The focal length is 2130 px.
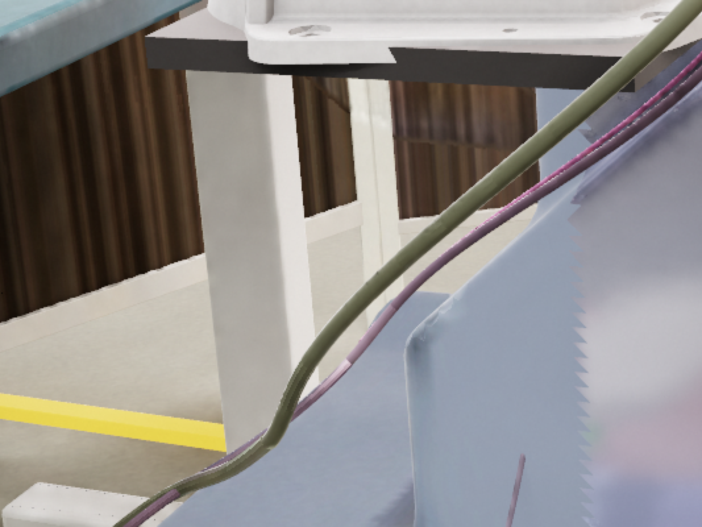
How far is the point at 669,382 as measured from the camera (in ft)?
3.42

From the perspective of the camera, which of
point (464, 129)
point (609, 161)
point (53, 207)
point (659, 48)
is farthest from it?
point (464, 129)

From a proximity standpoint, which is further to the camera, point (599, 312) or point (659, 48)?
point (599, 312)

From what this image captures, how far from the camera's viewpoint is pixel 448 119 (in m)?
2.45

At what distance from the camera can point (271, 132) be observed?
6.012 ft

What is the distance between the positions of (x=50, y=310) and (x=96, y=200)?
0.418 ft

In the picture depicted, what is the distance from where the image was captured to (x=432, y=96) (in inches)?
96.46

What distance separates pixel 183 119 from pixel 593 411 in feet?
4.36

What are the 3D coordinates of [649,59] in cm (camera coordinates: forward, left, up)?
(71.7, -10.1, 6.8)

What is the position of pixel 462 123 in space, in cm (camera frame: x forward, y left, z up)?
(244.8, -12.9, 16.1)

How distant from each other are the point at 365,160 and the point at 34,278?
435mm

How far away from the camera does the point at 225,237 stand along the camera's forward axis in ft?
6.19

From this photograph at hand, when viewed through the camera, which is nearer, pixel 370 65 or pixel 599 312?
pixel 370 65

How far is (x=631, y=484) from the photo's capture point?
107.0 cm

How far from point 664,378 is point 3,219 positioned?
1.30 m

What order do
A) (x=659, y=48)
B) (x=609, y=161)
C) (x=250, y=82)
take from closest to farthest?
(x=659, y=48)
(x=609, y=161)
(x=250, y=82)

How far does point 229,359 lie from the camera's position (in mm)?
1929

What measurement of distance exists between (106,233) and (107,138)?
105 mm

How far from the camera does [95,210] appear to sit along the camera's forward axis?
2.30 m

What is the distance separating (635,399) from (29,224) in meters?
1.30

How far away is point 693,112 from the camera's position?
3.245 feet

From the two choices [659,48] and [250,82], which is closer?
[659,48]

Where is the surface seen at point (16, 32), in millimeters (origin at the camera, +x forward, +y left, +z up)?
(929, 146, 101)
